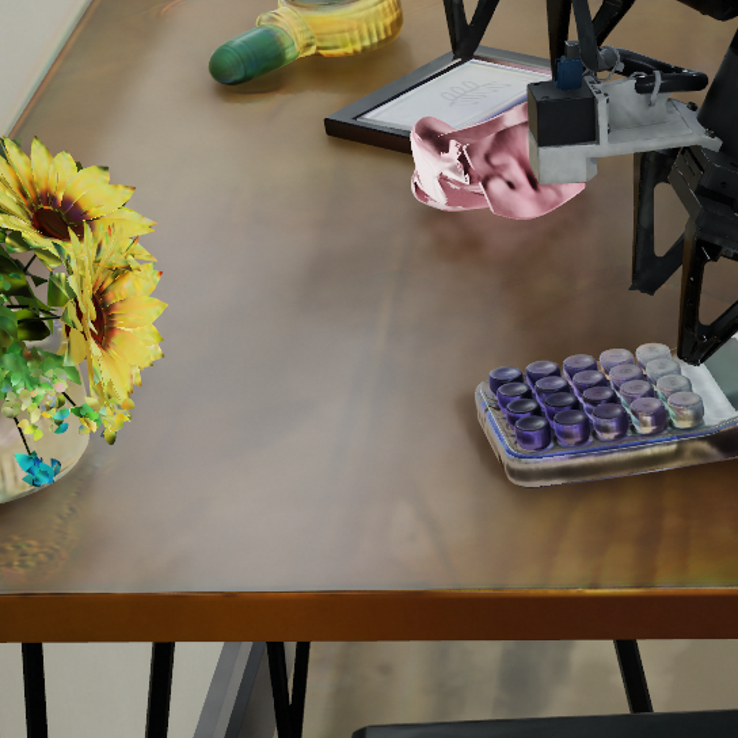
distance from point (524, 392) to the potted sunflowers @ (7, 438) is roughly 0.27 m
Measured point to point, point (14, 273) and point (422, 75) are 0.59 m apart.
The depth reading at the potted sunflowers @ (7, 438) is 1.62 m.
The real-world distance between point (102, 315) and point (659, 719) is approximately 0.35 m.
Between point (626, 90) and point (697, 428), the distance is 0.18 m.
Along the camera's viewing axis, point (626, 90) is 1.59 m out.
